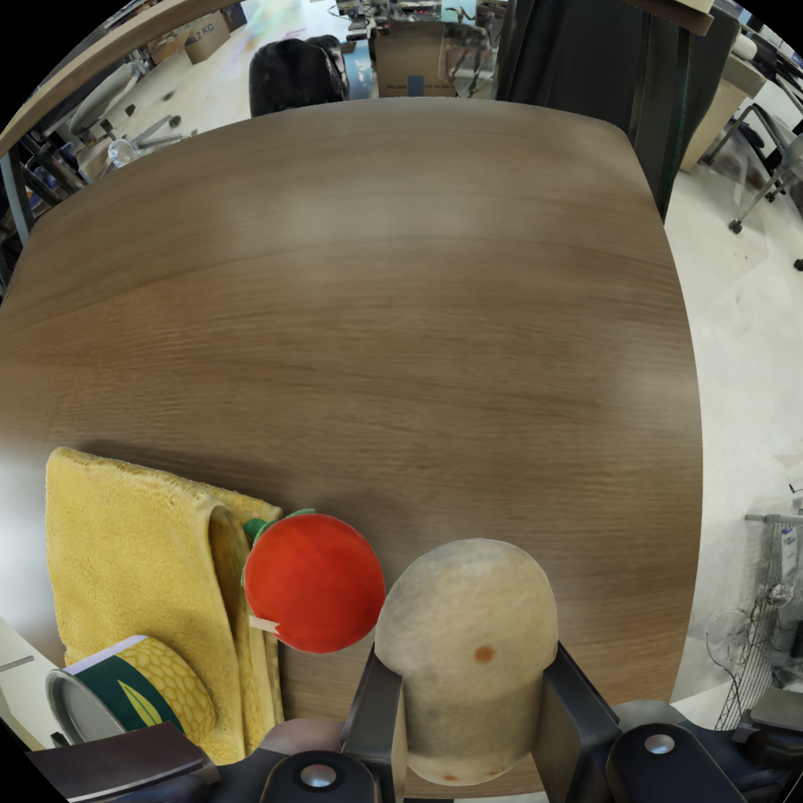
Lining my fingers up with the red plushie at (334, 566) takes a sideways move of 38mm left.
In the tool frame, the up-or-down offset from the tool line to the red plushie at (334, 566) is 18mm up.
The along-axis distance from the fingertips to the red plushie at (334, 566) works out to 34mm.
